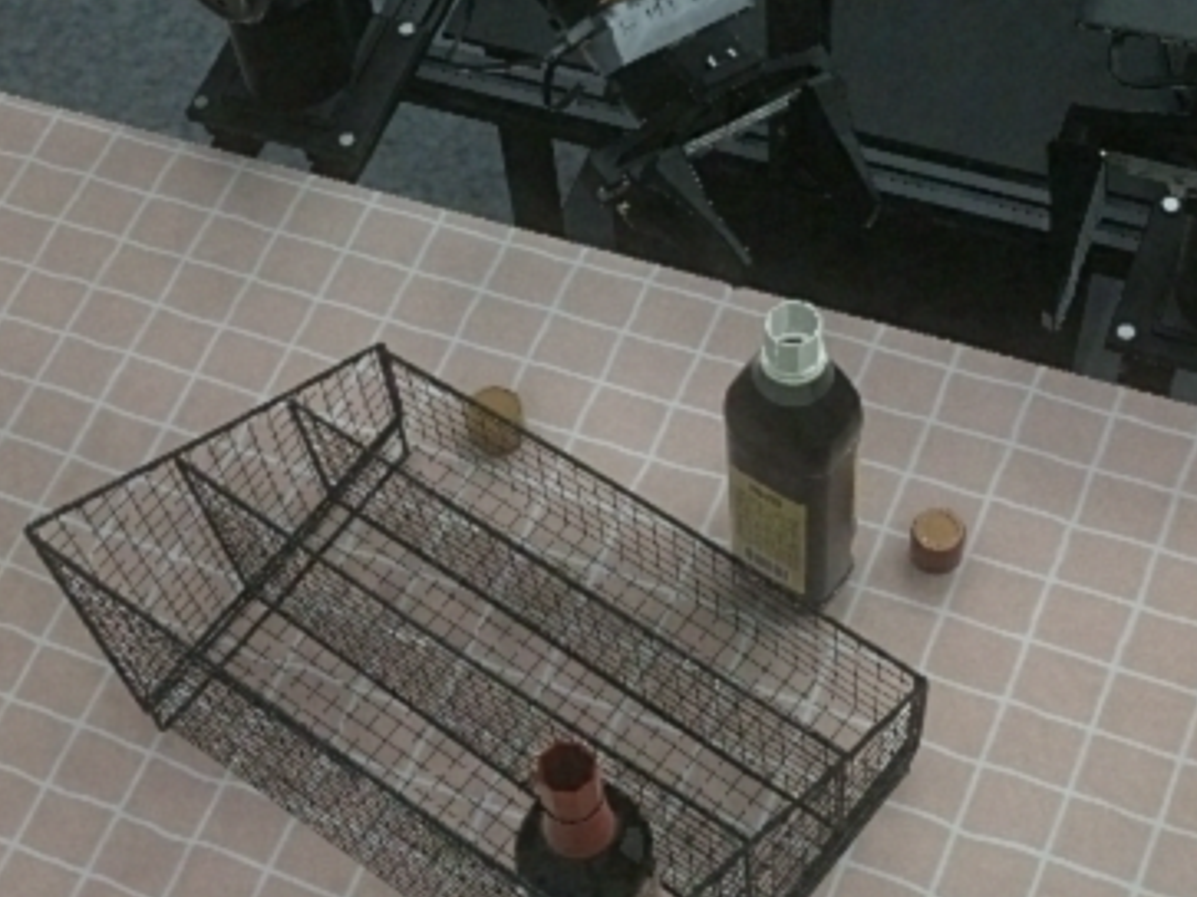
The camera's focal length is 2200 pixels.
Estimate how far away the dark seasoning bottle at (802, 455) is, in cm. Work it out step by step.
Real size ≈ 6.7 cm
Opposite edges: (725, 455), (860, 455)
Apparent size = 860 - 725 = 135 px
Distance = focal length · real size / apparent size = 2200 · 6.7 / 135 = 109.2 cm
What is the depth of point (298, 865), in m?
1.172
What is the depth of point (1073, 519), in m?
1.207
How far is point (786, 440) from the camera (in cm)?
105.0
